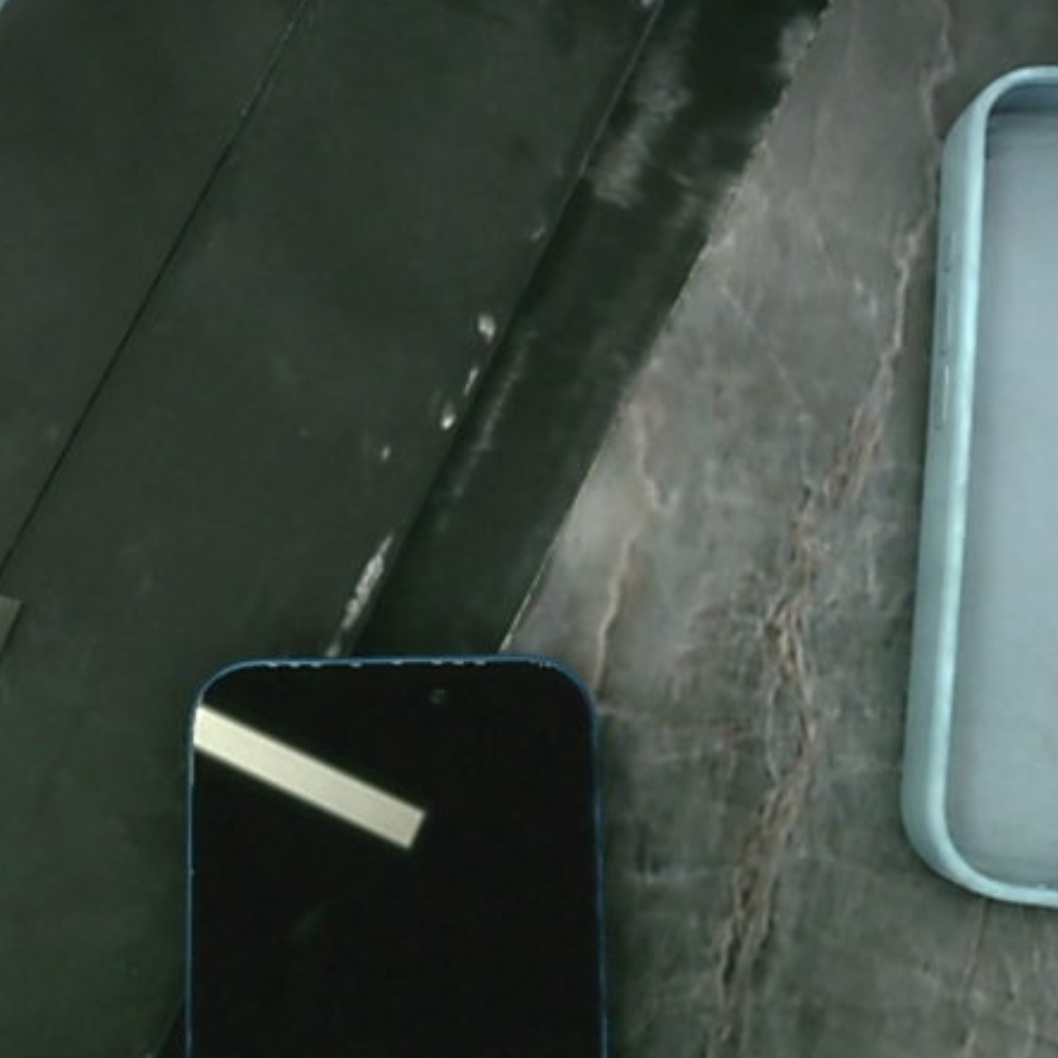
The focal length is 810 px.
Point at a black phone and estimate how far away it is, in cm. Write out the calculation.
Position in the image: (383, 875)
Opposite edges: (186, 968), (604, 968)
Size in the image = 604 - 186 = 418 px
Actual size ~ 7.0 cm
Depth = focal length * actual size / size in the image = 810 * 7.0 / 418 = 13.6 cm
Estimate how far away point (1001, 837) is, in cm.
14.5
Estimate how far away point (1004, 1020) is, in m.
0.14
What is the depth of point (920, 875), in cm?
14.7
